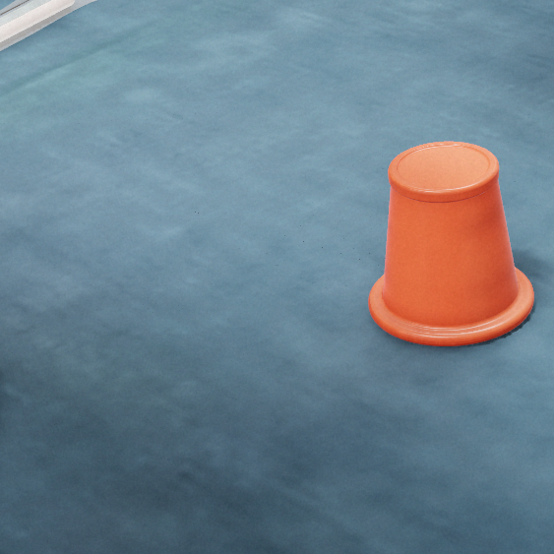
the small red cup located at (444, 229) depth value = 36 cm
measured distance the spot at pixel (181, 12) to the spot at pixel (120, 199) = 10 cm
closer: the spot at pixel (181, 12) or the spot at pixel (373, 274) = The spot at pixel (373, 274)
